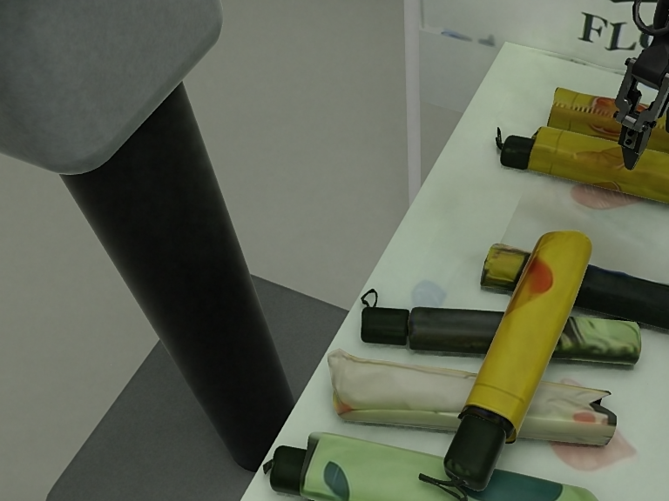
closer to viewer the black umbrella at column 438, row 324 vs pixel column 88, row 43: Pixel column 88, row 43
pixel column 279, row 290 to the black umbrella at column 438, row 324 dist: 27.6 inches
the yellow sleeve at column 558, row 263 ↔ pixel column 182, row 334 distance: 15.9 inches
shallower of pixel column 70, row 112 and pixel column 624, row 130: Pixel column 70, row 112
